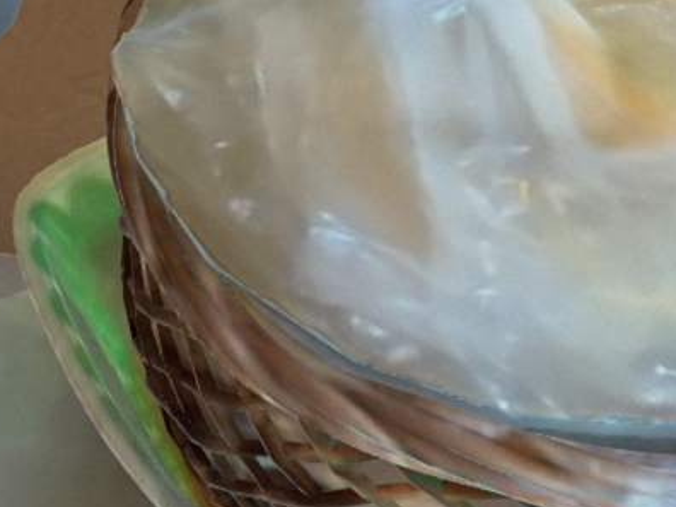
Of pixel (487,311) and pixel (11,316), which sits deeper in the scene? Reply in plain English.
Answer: Checking pixel (487,311) against pixel (11,316), the farther from the camera turns out to be pixel (11,316).
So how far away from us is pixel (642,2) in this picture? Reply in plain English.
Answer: Measured from the camera, pixel (642,2) is 31.2 centimeters away.
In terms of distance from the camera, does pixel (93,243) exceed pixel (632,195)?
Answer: Yep.
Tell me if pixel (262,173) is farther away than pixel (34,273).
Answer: Nope.
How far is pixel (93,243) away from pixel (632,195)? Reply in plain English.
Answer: The direct distance between pixel (93,243) and pixel (632,195) works out to 21.9 centimeters.
